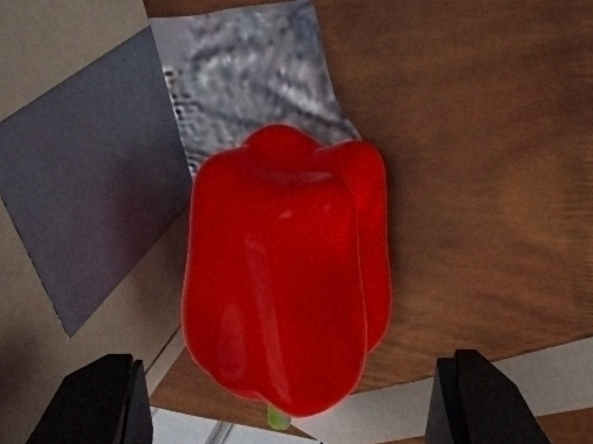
The gap from the gripper tips to the red bell pepper at 322,264 is around 2.6 centimeters.
To grasp the point at 587,180, the jaws have to slide right.
Right now, the point at 150,154 is 7.2 centimeters from the gripper tips.
The lateral shift required before the jaws line up with the point at 558,113 is 5.4 centimeters right.
Measured along the approach axis, the fingertips are short of the point at 558,113 by 4.2 centimeters.
